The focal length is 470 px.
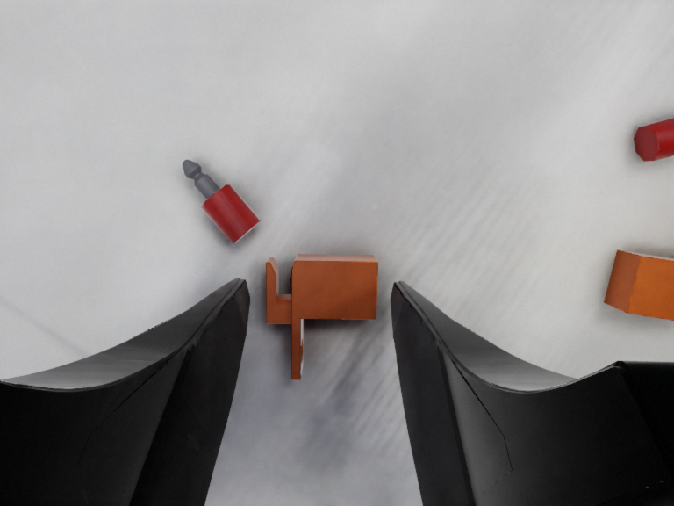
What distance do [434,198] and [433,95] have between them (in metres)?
0.035

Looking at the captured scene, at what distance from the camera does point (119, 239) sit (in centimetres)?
16.7

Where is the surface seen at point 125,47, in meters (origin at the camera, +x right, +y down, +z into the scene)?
(-0.071, -0.069, 0.156)

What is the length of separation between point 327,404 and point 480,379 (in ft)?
0.374

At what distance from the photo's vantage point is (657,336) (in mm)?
174

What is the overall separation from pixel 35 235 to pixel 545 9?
0.193 m

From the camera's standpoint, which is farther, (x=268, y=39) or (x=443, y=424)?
(x=268, y=39)

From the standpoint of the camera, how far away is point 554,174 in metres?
0.164

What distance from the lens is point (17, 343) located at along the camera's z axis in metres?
0.173

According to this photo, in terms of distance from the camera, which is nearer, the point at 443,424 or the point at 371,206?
the point at 443,424

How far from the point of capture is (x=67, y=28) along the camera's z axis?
155 mm

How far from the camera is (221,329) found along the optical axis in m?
0.121

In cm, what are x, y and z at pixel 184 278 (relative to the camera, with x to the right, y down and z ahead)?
(-5.5, 0.9, 16.9)

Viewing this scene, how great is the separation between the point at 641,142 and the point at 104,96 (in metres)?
0.184

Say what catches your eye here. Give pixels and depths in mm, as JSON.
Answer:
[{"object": "clip", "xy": [348, 283], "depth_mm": 155}, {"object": "tack", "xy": [234, 214], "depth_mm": 153}]

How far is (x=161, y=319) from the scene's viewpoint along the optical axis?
6.75 inches

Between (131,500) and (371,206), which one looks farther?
(371,206)

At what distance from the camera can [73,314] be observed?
0.171 m
